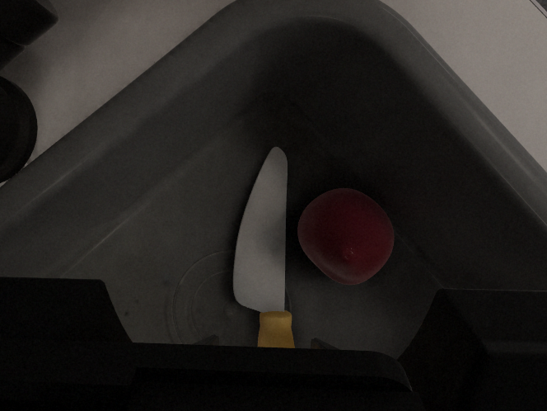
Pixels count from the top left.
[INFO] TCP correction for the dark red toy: 23 mm right, then 53 mm up
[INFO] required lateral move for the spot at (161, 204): left
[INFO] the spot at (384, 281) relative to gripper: 57 mm right, then 14 mm up, then 27 mm forward
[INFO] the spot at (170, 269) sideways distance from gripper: 47 mm left
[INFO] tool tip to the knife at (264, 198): 64 mm
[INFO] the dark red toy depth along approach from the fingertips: 7 mm
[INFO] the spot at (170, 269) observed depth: 171 mm
